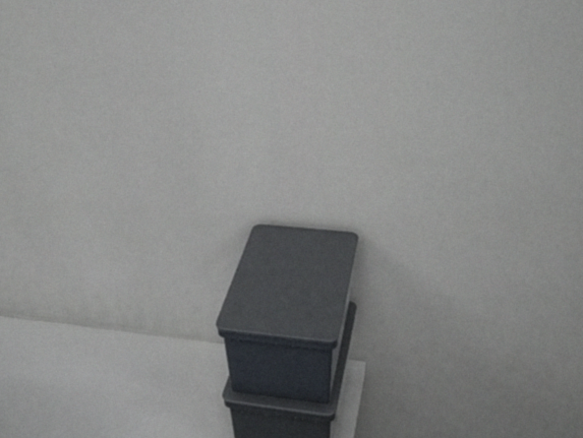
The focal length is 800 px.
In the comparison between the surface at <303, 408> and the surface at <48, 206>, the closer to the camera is the surface at <303, 408>.
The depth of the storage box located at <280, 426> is 1.127m.
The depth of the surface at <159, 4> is 1.058m.
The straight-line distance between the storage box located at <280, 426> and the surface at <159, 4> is 0.600m.
